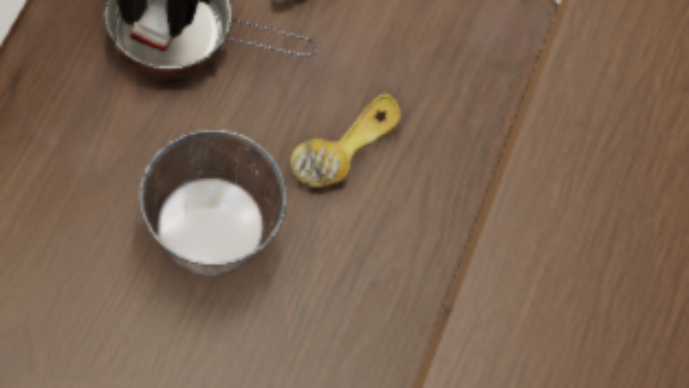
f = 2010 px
Q1. Wider than 30 centimetres? I mean the round open container at (219, 208).
A1. No.

Q2. what is distance of the round open container at (219, 208) to the camera
Roughly is fine.
A2. 157 centimetres.

Q3. From the camera, how far is the yellow brush? Roughly is fine.
A3. 160 centimetres.

